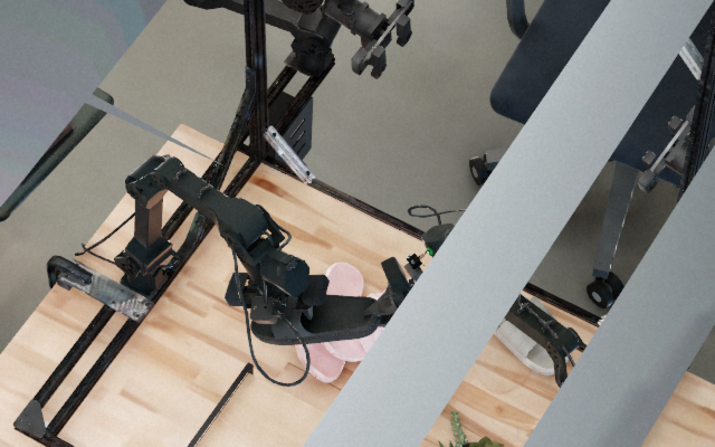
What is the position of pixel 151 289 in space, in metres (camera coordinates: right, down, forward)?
(-0.383, 0.123, 4.786)

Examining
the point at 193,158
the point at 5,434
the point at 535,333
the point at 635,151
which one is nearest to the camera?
the point at 535,333

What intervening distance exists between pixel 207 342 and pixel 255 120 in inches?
17.08

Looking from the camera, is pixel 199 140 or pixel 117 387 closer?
pixel 117 387

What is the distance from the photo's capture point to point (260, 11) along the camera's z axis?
15.170ft

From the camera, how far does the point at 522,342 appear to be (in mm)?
4716

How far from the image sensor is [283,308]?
4484mm

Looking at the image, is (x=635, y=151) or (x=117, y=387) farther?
(x=635, y=151)

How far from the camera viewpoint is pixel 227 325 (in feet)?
15.709

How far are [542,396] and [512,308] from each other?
463 mm

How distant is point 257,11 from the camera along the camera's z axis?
4609 mm

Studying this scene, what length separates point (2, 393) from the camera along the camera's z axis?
4.701 m

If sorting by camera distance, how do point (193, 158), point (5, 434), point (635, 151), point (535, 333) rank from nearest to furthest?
point (535, 333), point (5, 434), point (193, 158), point (635, 151)

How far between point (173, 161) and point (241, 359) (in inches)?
20.03

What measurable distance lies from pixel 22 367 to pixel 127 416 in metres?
0.223

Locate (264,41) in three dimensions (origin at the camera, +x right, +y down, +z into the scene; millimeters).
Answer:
(-170, -331, 4707)

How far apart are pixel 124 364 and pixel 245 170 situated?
0.479 meters

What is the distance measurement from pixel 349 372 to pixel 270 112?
0.628m

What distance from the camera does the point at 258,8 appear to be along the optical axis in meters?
4.607

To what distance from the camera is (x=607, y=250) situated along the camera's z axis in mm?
5755

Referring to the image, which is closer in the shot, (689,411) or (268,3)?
(689,411)

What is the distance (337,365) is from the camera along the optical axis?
4.711 metres

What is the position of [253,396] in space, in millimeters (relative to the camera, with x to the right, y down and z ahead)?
(-184, 303, 4534)
